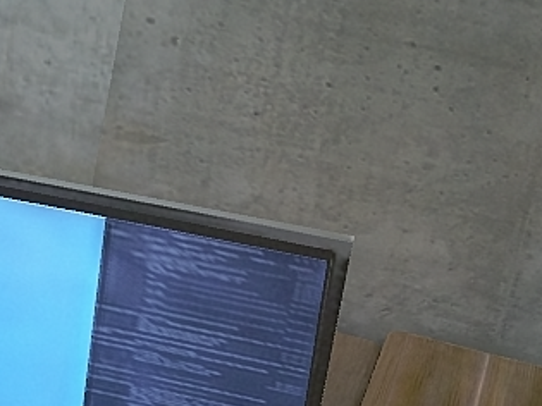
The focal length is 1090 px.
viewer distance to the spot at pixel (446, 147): 1.86 metres.
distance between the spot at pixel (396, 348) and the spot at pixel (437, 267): 0.16 metres.
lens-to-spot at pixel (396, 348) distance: 1.94 metres.
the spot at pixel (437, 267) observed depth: 1.94 metres.
